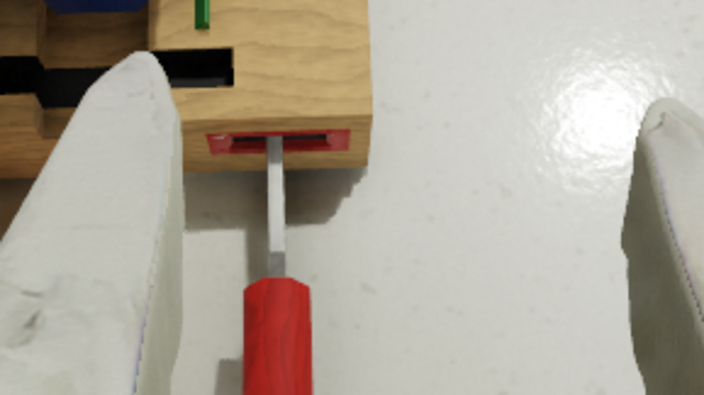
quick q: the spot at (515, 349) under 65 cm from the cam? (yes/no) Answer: yes
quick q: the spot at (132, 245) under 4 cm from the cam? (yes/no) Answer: no
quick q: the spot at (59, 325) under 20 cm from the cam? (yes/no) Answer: yes
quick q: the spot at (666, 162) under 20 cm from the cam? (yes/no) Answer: yes
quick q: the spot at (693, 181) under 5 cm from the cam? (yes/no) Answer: no
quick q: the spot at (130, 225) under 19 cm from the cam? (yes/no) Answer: yes
